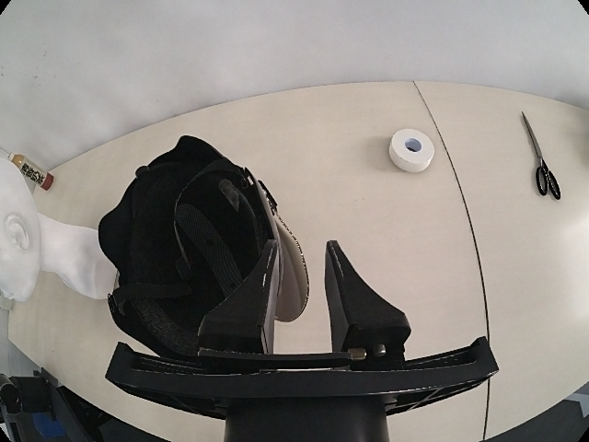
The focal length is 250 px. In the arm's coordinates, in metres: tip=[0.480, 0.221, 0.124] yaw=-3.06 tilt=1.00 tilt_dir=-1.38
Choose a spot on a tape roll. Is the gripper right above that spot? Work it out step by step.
Tape roll: at (415, 138)
Spot straight below the gripper: (322, 289)
Error right in the image ≈ 0.169 m
Error up in the image ≈ 0.224 m
Image right, in the arm's axes = (cos(yaw), sin(yaw)) = (cos(-3.06), sin(-3.06)) = (-0.997, -0.082)
Image up, in the arm's axes = (-sin(yaw), cos(yaw)) = (0.082, -0.997)
Move = error right * image right + error up * image up = 0.169 * (-0.997, -0.082) + 0.224 * (0.082, -0.997) = (-0.150, -0.237) m
New position = tip + move = (0.480, 0.221) + (-0.150, -0.237) = (0.330, -0.016) m
Distance to move = sqrt((-0.150)^2 + (-0.237)^2) = 0.280 m
Lined up (within 0.02 m)? 0.280 >= 0.02, so no
